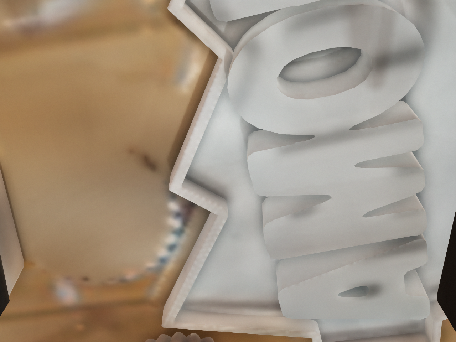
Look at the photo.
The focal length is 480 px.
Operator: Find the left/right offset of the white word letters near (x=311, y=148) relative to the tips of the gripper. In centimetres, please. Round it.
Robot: 2 cm right
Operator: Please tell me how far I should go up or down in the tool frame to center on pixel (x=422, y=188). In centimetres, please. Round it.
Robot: 2 cm down
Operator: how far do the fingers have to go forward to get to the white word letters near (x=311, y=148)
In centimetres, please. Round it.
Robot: 5 cm
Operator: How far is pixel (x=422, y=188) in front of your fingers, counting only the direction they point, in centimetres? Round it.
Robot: 5 cm
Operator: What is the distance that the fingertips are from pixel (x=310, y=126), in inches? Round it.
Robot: 2 in
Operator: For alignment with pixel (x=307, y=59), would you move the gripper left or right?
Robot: Right
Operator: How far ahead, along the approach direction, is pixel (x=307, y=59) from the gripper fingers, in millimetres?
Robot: 59 mm
